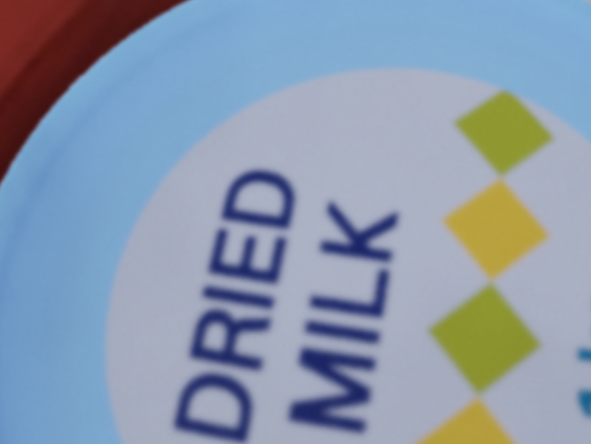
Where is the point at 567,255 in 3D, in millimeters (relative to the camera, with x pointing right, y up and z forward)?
(33, -4, 82)

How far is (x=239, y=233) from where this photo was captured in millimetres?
87

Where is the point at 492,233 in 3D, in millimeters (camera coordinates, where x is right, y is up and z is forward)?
(24, -1, 84)

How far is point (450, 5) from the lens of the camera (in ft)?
0.32

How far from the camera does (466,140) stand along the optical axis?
8.9cm

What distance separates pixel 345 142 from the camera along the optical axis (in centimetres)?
9.0

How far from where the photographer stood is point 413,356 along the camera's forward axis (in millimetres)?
79

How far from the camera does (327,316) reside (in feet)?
0.27

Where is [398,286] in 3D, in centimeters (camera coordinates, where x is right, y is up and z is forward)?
(1.2, -0.8, 8.2)

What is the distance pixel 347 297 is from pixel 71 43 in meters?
0.08

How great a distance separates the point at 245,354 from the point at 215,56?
0.139ft

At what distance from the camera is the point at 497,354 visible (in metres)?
0.08

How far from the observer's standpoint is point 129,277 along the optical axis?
8.6 cm

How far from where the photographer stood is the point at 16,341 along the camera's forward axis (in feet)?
0.28
